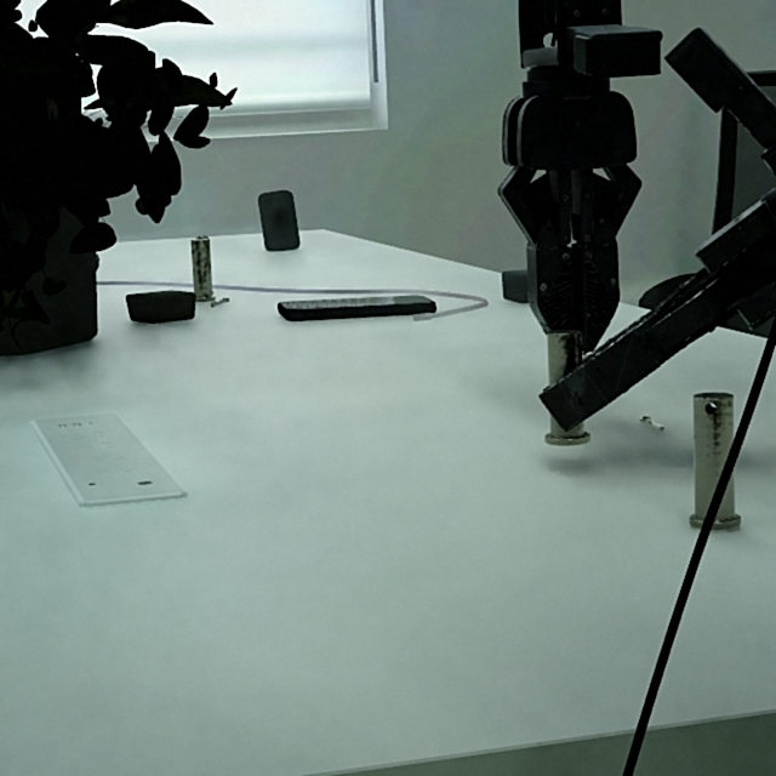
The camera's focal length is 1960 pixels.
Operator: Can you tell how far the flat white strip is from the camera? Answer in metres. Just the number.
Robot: 1.2
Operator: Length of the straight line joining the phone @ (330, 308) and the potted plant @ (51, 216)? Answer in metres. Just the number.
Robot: 0.3
